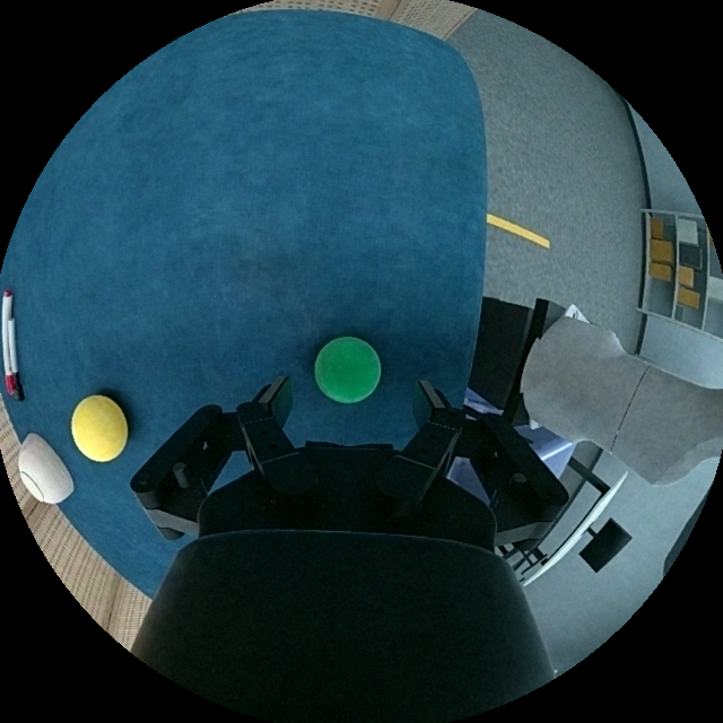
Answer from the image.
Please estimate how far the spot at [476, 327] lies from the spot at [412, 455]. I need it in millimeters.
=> 215 mm.
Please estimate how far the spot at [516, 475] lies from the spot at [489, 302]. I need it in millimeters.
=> 325 mm.
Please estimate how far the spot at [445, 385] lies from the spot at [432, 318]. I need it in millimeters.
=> 77 mm.
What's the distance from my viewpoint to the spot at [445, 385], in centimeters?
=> 26.2 cm.
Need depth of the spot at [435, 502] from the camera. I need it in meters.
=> 0.060 m.
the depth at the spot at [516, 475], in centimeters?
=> 6.6 cm.
